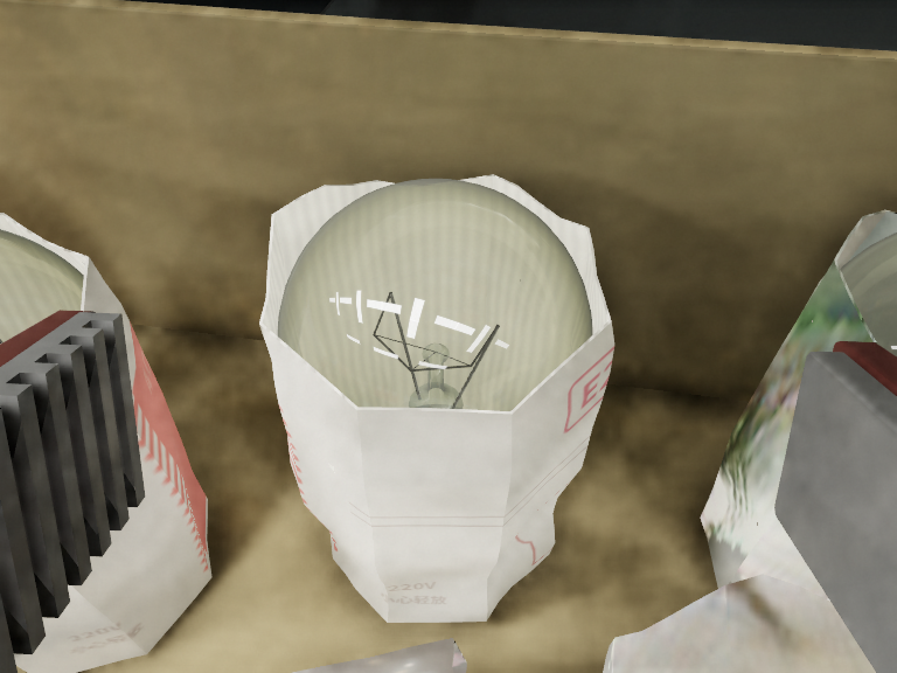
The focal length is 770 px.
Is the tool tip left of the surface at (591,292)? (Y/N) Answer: Y.
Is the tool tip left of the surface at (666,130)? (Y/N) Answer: Y.
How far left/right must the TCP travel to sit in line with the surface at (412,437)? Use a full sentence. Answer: Compared with the fingertips, the surface at (412,437) sits off to the side by 0.6 cm left.
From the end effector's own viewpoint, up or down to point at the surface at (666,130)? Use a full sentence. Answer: For the fingers to point right at the surface at (666,130), the wrist-cam view says move up.
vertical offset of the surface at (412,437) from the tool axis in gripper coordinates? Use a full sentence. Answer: The up/down offset of the surface at (412,437) from the tool axis, in the gripper's frame, is 1.2 cm down.
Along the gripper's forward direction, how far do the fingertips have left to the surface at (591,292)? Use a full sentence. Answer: The approach-axis offset between the TCP and the surface at (591,292) is 4.5 cm.
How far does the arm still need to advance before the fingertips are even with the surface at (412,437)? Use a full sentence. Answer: The remaining forward travel before the fingers are even with the surface at (412,437) is 1.9 cm.
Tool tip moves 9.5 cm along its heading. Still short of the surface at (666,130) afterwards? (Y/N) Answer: N.
